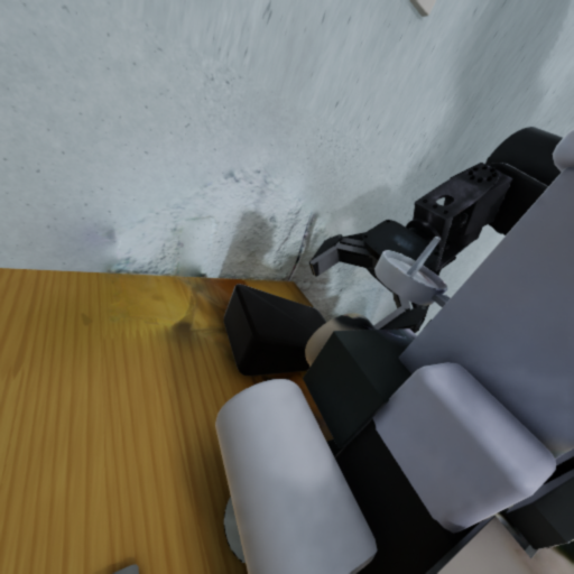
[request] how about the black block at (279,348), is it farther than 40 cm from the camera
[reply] No
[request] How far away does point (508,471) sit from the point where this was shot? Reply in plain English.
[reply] Somewhere near 8.9 cm.
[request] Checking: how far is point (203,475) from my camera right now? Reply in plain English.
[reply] Maybe 17.2 cm.
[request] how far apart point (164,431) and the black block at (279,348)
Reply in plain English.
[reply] Just about 10.4 cm.
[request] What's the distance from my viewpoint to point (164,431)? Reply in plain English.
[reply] It's roughly 18.4 cm from the lens.
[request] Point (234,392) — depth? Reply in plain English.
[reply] 22.9 cm, roughly.
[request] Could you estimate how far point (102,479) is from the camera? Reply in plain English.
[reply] 15.2 cm from the camera.
